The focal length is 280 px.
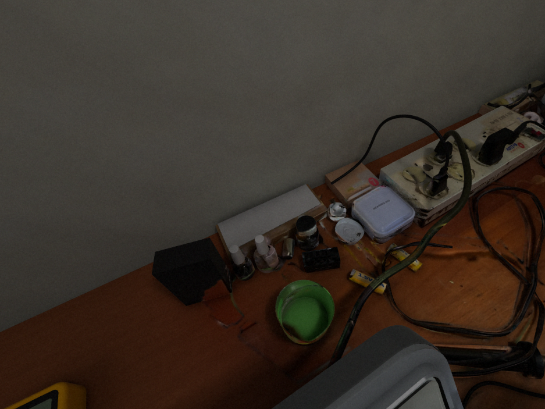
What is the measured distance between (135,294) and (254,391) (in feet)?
0.661

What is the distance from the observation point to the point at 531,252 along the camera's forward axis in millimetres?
332

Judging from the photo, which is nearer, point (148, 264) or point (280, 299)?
point (280, 299)

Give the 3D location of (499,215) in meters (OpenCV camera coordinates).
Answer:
(0.333, 0.016, 0.373)

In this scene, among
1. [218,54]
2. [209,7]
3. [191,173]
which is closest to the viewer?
[209,7]

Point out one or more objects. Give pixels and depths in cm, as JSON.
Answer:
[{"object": "black carton", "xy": [188, 270], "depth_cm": 31.1}, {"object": "small black box", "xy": [330, 254], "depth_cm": 36.1}, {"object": "white rectangular block", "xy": [252, 222], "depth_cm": 41.4}, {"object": "green plastic cup", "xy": [305, 307], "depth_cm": 34.1}, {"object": "small white box", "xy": [381, 210], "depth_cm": 37.5}]

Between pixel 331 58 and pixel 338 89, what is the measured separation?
0.044m

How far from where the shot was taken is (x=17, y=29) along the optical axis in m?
0.211

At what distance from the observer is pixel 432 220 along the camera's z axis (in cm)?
38.5

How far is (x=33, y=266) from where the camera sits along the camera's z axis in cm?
35.1

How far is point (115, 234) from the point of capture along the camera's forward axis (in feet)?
1.200

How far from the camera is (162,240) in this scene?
40.6 cm

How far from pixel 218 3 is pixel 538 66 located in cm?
65.1

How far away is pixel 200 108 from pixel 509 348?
0.397 metres

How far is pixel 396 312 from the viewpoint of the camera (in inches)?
12.59

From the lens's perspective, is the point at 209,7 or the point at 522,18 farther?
the point at 522,18

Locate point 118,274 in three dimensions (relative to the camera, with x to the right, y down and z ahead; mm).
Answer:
(-207, 96, 417)

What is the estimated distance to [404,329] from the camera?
0.145 metres
